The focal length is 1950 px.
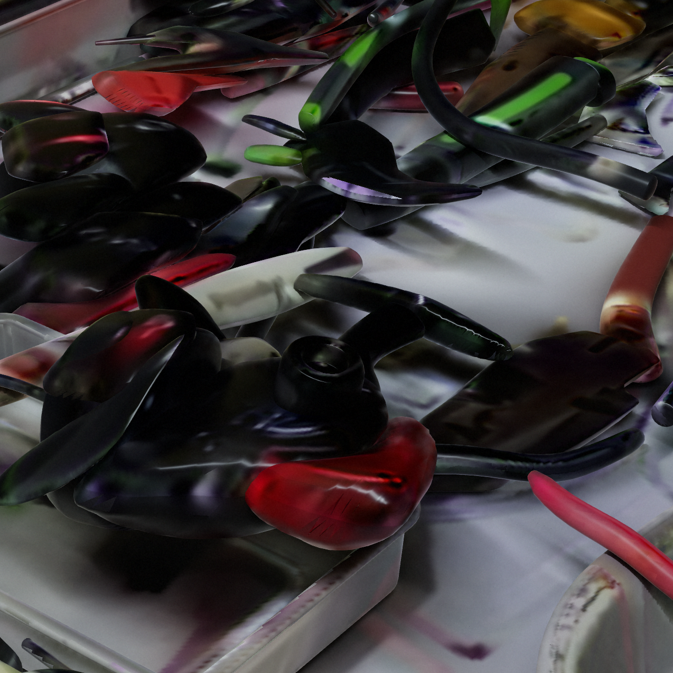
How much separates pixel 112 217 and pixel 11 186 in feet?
0.18

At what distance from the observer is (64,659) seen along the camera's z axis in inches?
15.03

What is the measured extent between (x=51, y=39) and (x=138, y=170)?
0.11m

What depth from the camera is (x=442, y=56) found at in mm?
598

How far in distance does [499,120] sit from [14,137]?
0.450 ft

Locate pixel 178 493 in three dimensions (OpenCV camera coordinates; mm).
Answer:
(-31, 31, 378)

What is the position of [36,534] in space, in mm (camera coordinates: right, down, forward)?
(-66, 44, 432)

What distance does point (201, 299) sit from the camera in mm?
463

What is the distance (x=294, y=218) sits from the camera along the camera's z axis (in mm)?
514

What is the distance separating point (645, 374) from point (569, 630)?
0.393 ft

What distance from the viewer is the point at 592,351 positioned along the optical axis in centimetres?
47.5

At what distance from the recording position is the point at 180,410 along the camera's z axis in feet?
1.29

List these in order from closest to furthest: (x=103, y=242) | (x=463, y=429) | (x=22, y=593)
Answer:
(x=22, y=593) → (x=463, y=429) → (x=103, y=242)

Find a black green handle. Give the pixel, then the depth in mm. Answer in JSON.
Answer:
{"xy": [354, 76], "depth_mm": 572}

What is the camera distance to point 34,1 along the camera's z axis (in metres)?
0.60

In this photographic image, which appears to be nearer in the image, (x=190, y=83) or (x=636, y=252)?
(x=636, y=252)

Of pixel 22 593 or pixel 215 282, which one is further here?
pixel 215 282

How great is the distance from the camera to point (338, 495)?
1.184 feet
